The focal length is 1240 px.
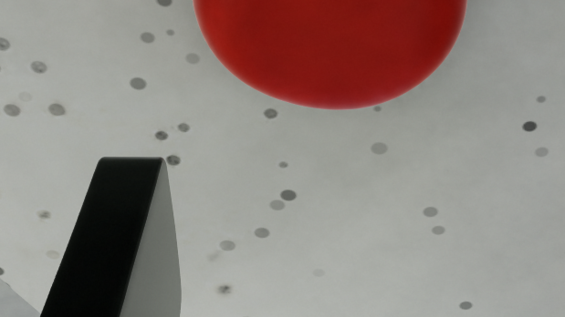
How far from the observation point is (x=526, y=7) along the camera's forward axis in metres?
0.243

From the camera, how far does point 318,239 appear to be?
0.964ft

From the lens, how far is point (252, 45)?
205 mm

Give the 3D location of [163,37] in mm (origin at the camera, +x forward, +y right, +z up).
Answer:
(254, -24, 25)

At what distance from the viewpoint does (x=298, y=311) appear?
0.313m

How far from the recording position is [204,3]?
0.203 m

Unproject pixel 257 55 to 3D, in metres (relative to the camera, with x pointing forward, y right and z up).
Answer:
(0.206, -0.004, 0.017)

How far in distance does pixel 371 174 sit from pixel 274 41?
0.080m

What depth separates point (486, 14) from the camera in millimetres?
244

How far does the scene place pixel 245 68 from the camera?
0.210 m

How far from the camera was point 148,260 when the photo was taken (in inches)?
4.97

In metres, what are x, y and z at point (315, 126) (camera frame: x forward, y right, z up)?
(0.268, 0.007, 0.007)

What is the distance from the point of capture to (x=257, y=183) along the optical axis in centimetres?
28.2
